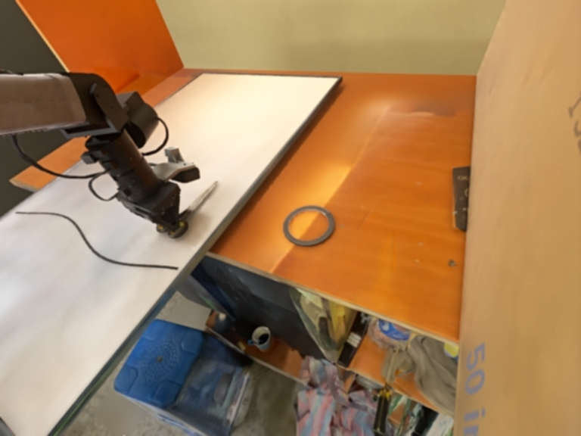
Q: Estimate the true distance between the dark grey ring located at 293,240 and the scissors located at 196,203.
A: Approximately 22.2 cm
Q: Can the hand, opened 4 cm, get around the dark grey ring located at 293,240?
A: No
